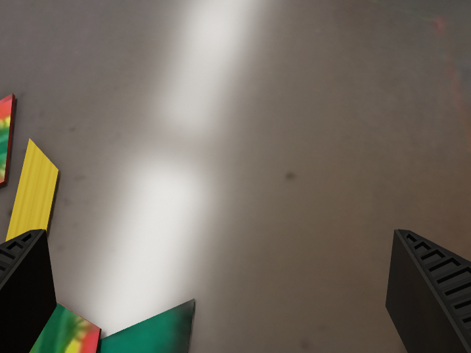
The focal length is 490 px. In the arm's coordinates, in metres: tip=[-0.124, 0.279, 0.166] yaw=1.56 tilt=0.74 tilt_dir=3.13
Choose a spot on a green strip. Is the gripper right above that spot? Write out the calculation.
Green strip: at (158, 346)
Spot straight below the gripper: (228, 276)
Gap right in the picture ≈ -0.036 m
Gap up in the picture ≈ -0.035 m
Picture right, in the arm's axes = (cos(yaw), sin(yaw)) = (cos(1.56), sin(1.56)) = (0.011, 1.000)
Picture up, in the arm's axes = (-sin(yaw), cos(yaw)) = (-1.000, 0.011)
Move = gap right × picture right + gap up × picture up = -0.036 × (0.011, 1.000) + (-0.035) × (-1.000, 0.011) = (0.035, -0.036) m
Goal = tip + move = (-0.124, 0.279) + (0.035, -0.036) = (-0.089, 0.243) m
Length of the move = √(0.035² + (-0.036)²) = 0.050 m
Lined up (within 0.02 m)? 0.050 ≥ 0.02, so no
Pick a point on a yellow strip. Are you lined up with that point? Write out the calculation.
Yellow strip: at (27, 201)
Spot straight below the gripper: (228, 276)
Gap right in the picture ≈ -0.117 m
Gap up in the picture ≈ 0.042 m
Picture right, in the arm's axes = (cos(yaw), sin(yaw)) = (cos(1.56), sin(1.56)) = (0.011, 1.000)
Picture up, in the arm's axes = (-sin(yaw), cos(yaw)) = (-1.000, 0.011)
Move = gap right × picture right + gap up × picture up = -0.117 × (0.011, 1.000) + 0.042 × (-1.000, 0.011) = (-0.043, -0.117) m
Goal = tip + move = (-0.124, 0.279) + (-0.043, -0.117) = (-0.167, 0.162) m
Length of the move = √((-0.043)² + (-0.117)²) = 0.125 m
Lined up (within 0.02 m)? 0.125 ≥ 0.02, so no
